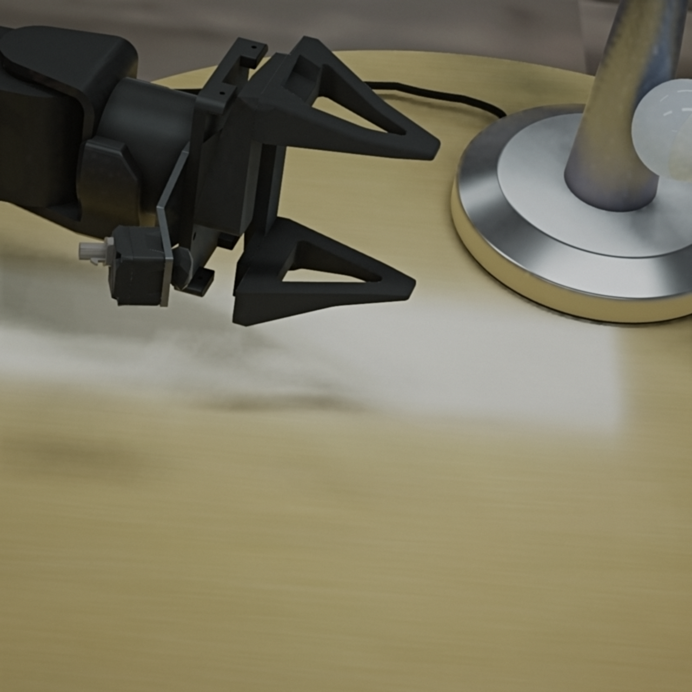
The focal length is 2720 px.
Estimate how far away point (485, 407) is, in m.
1.277
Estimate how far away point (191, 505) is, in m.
1.207
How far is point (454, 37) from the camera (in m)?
2.725
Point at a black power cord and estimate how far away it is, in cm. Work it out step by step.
Position in the image: (494, 110)
Edge pixels: (369, 81), (504, 112)
Size in pixels = √((504 - 369)² + (112 - 81)²) = 139 px
Real size ≈ 7.3 cm
Distance = focal length × real size / size in pixels = 2720 × 7.3 / 139 = 142.8 cm
